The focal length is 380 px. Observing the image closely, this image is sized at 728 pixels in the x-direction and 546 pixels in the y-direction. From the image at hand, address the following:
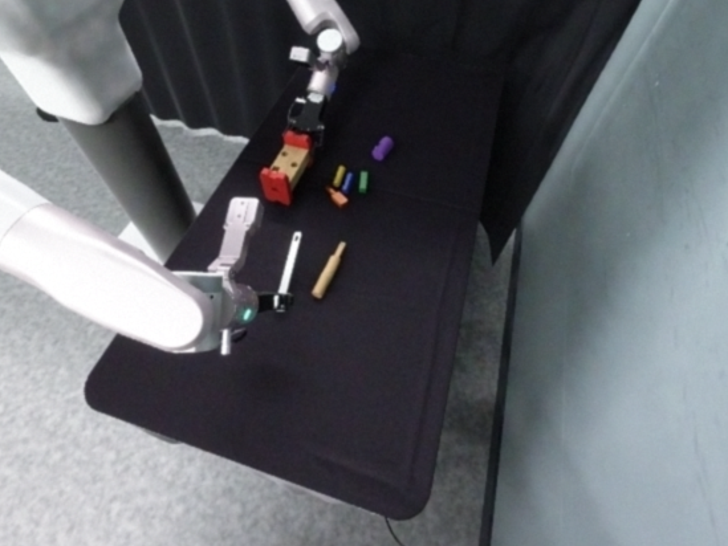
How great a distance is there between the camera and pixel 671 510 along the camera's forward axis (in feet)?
1.663

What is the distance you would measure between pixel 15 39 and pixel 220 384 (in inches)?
24.27

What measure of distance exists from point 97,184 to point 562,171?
2.071 m

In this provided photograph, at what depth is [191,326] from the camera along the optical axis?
348 millimetres

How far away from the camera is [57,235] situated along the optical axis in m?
0.334

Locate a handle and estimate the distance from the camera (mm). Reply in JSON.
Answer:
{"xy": [333, 261], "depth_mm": 754}

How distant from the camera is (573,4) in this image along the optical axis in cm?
99.7

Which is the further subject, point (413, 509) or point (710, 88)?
point (710, 88)

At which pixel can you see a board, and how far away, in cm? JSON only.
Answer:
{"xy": [292, 159], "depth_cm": 84.2}

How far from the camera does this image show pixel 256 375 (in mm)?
658

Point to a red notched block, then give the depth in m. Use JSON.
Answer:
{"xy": [272, 180], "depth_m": 0.792}

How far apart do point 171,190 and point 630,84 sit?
3.979 ft

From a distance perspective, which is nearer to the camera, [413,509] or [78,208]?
[413,509]

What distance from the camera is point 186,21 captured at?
1520 mm

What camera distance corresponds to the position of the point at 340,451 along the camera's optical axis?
604 millimetres

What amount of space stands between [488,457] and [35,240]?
1.343m

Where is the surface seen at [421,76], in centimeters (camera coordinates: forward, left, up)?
(110.9, -16.8, 58.8)

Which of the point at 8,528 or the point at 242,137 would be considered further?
the point at 242,137

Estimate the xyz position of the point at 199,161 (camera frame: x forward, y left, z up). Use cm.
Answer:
(192.9, 85.4, 58.3)

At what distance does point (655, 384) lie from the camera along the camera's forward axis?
1.947ft
